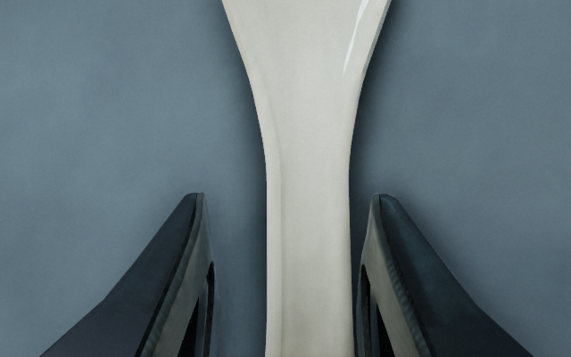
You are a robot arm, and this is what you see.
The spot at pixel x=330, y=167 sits 1.3 centimetres from the gripper's fingertips.
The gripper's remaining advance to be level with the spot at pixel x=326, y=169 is 0.7 centimetres.
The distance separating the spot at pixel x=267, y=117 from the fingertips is 1.9 centimetres.
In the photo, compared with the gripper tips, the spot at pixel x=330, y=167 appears higher.
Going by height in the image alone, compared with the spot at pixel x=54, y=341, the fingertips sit higher.
